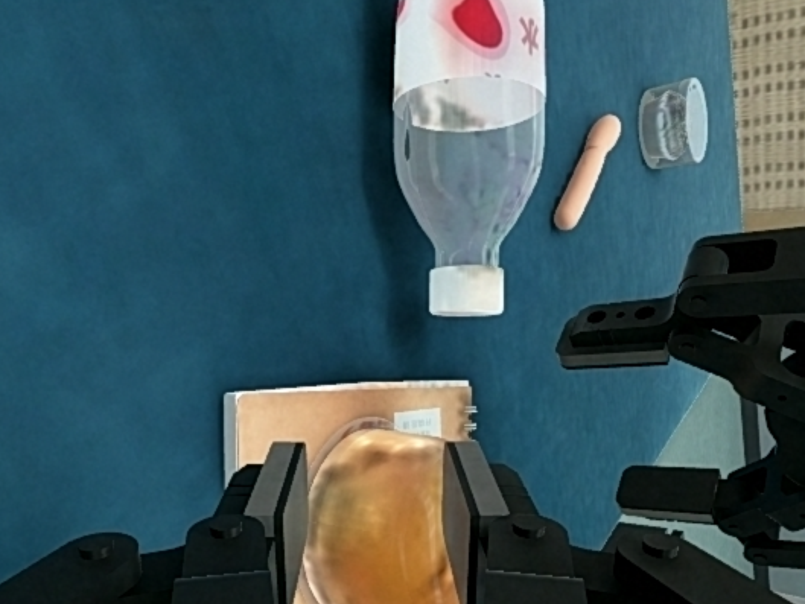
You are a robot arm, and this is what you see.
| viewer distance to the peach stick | 47 cm. |
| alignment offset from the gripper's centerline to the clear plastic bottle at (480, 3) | 4 cm right and 12 cm up. |
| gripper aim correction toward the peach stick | 15 cm right and 8 cm up. |
